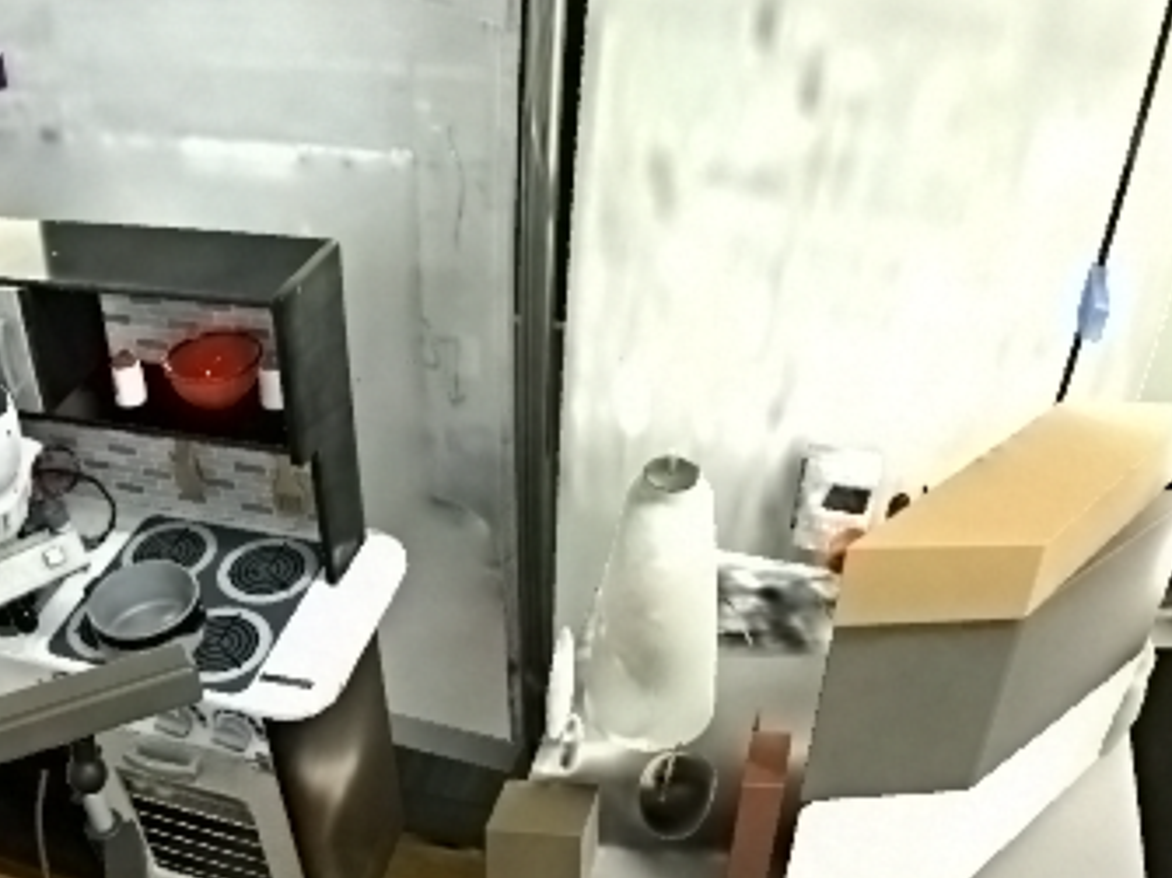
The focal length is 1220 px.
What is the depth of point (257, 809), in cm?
127.2
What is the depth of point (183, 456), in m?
1.294
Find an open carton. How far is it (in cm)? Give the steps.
Position in the image: (1044, 505)
Edge pixels: (978, 458), (1063, 582)
Apparent span = √((1063 − 978)² + (582 − 458)²) = 150 px
Physical span ≈ 8.4 cm
Depth = focal length × physical span ÷ apparent span = 1220 × 8.4 ÷ 150 = 68.3 cm
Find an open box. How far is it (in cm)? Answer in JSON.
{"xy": [932, 690], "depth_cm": 68.1}
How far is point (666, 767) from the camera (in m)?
0.798
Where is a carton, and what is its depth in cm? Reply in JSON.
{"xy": [858, 834], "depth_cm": 73.6}
